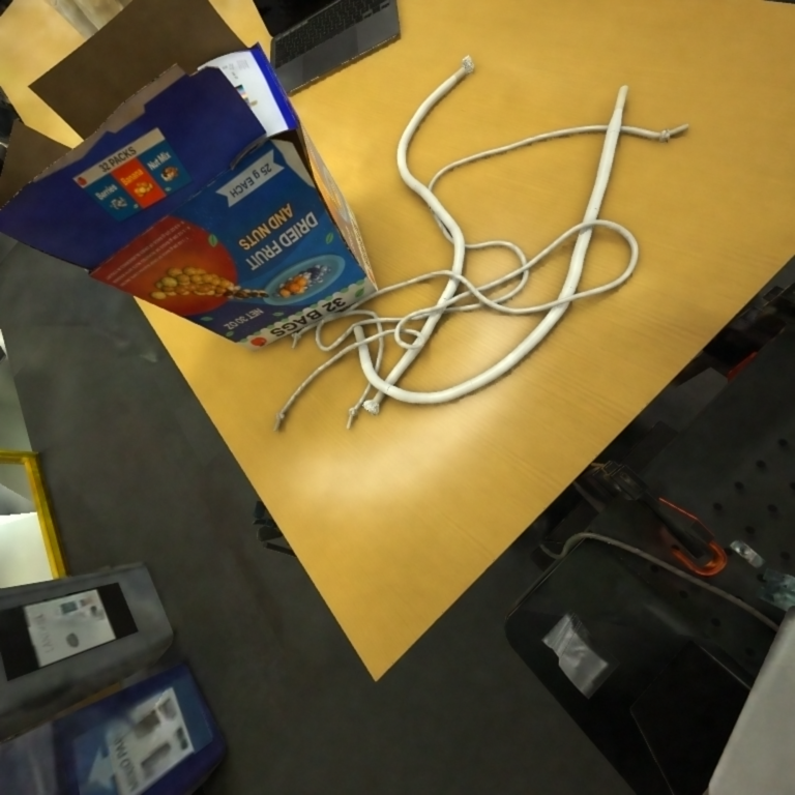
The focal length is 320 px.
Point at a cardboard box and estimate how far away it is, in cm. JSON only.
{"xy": [166, 204], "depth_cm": 30.1}
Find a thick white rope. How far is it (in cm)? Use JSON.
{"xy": [461, 72], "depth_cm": 52.8}
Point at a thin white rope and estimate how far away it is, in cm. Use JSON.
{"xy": [554, 135], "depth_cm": 44.6}
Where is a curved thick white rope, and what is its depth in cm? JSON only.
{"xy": [531, 339], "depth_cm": 37.8}
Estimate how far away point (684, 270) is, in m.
0.35
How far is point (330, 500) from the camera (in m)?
0.43
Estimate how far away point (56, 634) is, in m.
1.25
